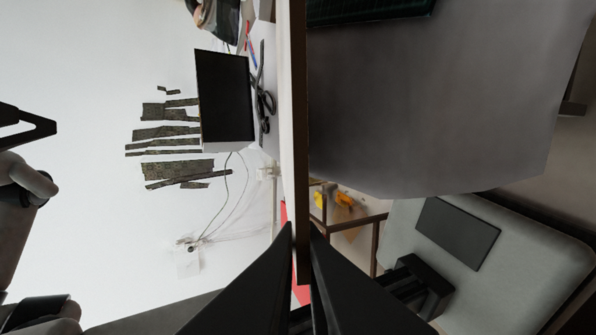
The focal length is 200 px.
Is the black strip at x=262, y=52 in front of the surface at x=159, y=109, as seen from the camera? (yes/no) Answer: yes
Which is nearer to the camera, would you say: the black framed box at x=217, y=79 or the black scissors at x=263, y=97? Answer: The black scissors is nearer.
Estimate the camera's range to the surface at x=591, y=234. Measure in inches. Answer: That's 18.2 in.
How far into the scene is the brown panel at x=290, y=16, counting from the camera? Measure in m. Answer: 0.072 m from the camera.
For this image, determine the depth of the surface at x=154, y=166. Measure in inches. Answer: Roughly 49.8 in.
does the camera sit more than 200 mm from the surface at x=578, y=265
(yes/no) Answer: yes
